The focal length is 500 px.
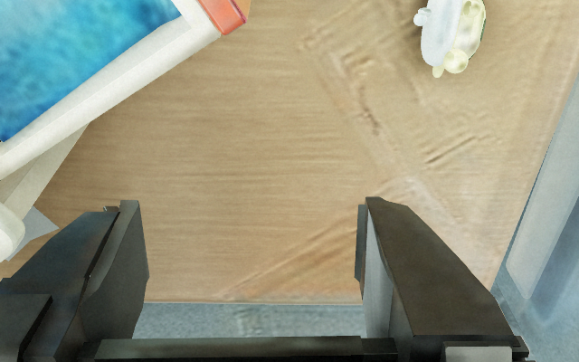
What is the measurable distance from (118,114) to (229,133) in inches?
2.19

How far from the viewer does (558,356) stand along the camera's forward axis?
0.388 meters

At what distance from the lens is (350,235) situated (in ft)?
0.967

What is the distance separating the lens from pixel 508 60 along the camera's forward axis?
23.9 cm

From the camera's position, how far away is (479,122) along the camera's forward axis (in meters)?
0.257

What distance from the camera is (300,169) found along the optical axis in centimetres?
26.9

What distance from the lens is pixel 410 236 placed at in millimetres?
98

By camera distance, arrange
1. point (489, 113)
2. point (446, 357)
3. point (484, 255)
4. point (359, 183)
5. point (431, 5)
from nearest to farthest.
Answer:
point (446, 357) → point (431, 5) → point (489, 113) → point (359, 183) → point (484, 255)

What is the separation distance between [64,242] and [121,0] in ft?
0.378

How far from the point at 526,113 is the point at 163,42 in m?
0.190

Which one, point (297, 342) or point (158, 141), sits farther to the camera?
point (158, 141)

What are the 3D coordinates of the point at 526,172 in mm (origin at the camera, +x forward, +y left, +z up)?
(274, -130, 5)

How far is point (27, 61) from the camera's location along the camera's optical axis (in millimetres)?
182

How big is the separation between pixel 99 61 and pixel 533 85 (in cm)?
20.0

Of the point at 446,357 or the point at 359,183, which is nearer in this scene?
the point at 446,357

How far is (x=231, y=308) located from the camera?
0.339 metres

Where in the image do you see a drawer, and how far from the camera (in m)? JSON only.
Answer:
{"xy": [39, 139], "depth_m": 0.159}

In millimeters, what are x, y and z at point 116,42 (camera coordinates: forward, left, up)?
(188, 65, 52)
